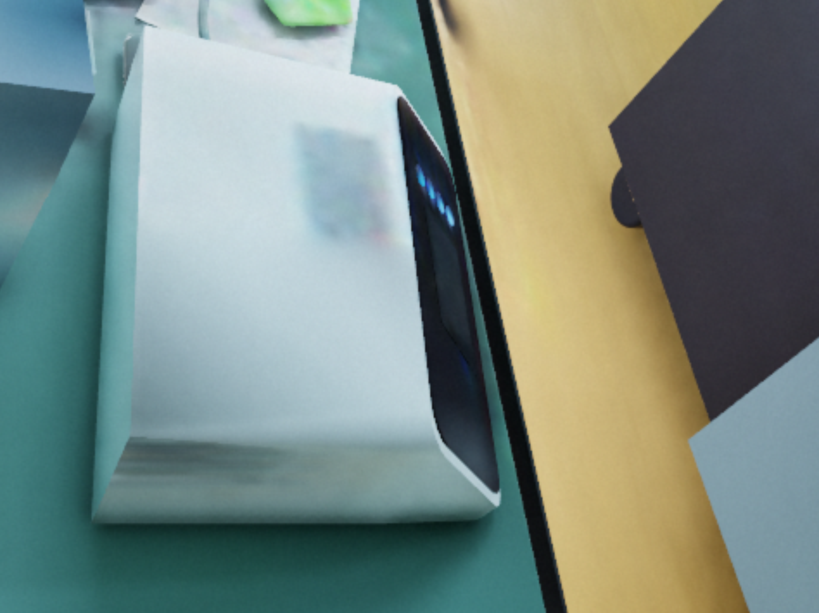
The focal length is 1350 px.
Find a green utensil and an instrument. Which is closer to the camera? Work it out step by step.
Green utensil: at (301, 7), depth: about 77.7 cm
Instrument: at (349, 356), depth: about 56.9 cm
Compare the depths: 56.9 < 77.7
Answer: instrument
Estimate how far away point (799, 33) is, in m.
1.661
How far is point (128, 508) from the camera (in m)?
0.547
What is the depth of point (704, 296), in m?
1.749
